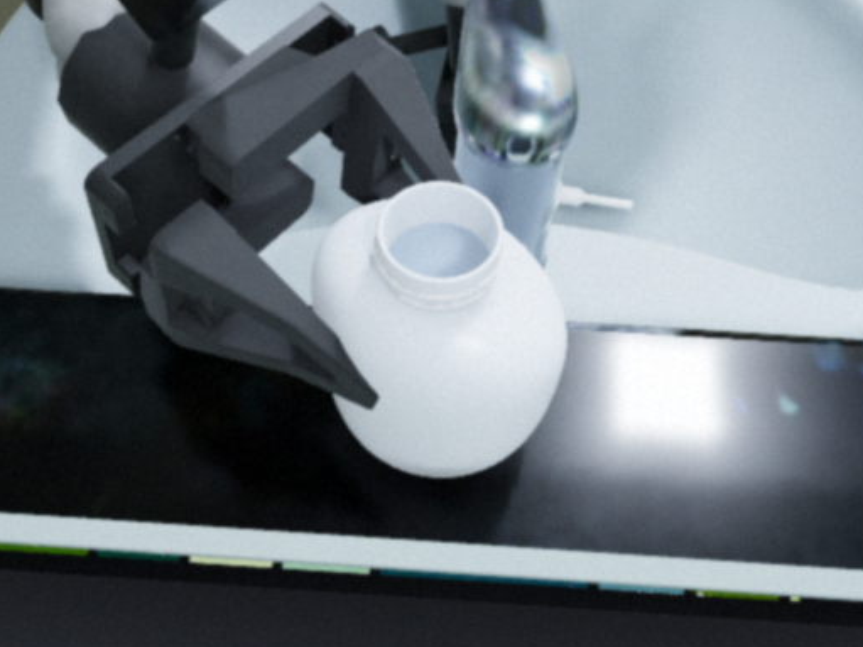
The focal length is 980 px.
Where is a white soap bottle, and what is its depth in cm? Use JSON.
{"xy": [453, 289], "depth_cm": 26.2}
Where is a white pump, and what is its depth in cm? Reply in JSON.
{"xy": [566, 193], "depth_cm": 66.3}
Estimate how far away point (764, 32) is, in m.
0.656
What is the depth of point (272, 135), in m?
0.295
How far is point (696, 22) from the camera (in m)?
0.681
